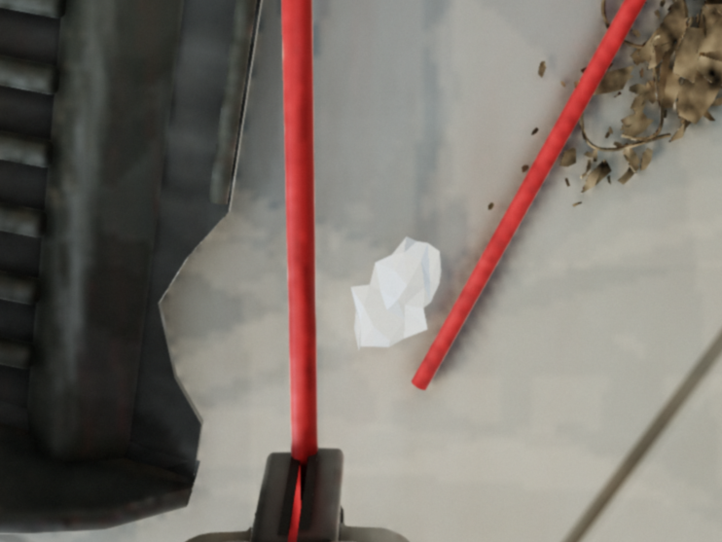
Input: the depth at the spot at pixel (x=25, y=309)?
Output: The range from the camera to the spot at pixel (x=25, y=309) is 0.210 meters.
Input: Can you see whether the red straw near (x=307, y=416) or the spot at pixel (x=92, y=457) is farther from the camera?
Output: Of the red straw near (x=307, y=416) and the spot at pixel (x=92, y=457), the more distant from the viewpoint is the spot at pixel (x=92, y=457).
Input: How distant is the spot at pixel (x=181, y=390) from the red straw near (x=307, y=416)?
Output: The red straw near (x=307, y=416) and the spot at pixel (x=181, y=390) sit about 0.072 meters from each other.
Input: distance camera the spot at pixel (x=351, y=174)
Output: The distance from the camera to the spot at pixel (x=351, y=174) comes out to 0.233 meters.
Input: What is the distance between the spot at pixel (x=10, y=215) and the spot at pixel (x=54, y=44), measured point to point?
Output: Taking depth into account, the spot at pixel (x=10, y=215) and the spot at pixel (x=54, y=44) are 0.044 meters apart.
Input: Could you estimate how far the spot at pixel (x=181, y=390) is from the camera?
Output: The picture puts the spot at pixel (x=181, y=390) at a depth of 0.213 meters.
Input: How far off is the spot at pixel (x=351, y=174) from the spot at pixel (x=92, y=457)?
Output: The estimated distance from the spot at pixel (x=351, y=174) to the spot at pixel (x=92, y=457) is 0.108 meters.
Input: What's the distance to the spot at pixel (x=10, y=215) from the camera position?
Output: Along the camera's viewing axis, the spot at pixel (x=10, y=215) is 0.199 meters out.
